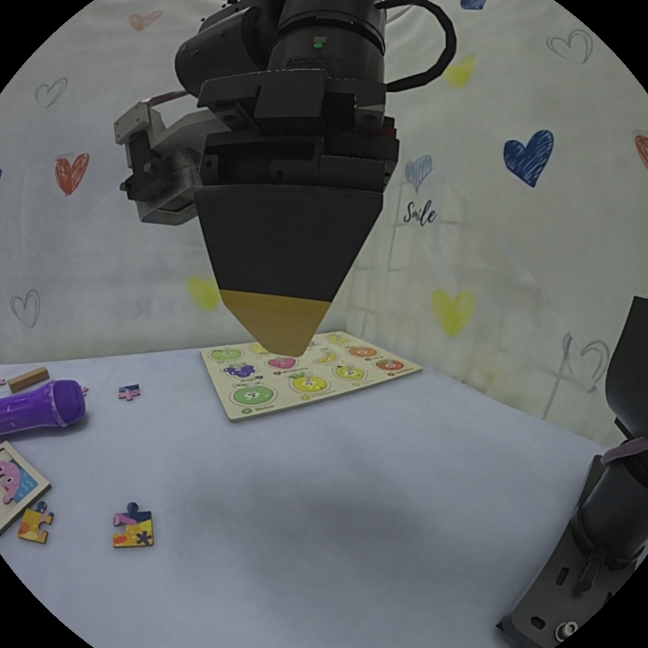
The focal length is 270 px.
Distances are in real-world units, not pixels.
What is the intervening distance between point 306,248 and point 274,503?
0.179 meters

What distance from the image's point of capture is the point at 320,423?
0.274m

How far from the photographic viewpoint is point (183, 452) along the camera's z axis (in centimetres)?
20.5

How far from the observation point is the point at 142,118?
0.081 meters

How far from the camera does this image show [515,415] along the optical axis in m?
0.274

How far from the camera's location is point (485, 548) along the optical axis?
4.53 inches

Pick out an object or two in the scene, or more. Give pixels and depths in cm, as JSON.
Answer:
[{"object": "fruit puzzle board", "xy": [219, 378], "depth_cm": 34.3}, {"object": "purple toy microphone", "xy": [26, 411], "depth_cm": 14.8}]

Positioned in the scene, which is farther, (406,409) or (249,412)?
(406,409)

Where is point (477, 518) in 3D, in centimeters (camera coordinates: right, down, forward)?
(11.2, 14.3, 14.3)

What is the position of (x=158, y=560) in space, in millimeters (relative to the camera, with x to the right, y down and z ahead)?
(-100, 143, 99)

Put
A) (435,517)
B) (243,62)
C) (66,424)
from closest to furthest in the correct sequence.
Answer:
(243,62)
(435,517)
(66,424)

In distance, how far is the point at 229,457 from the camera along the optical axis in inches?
8.23

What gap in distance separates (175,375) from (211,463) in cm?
19.7

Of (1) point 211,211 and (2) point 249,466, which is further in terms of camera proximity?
(2) point 249,466

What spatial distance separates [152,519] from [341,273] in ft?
0.657

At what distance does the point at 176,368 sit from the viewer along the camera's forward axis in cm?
37.2

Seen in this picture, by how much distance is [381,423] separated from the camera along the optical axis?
275 mm

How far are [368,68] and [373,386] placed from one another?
34.2 cm
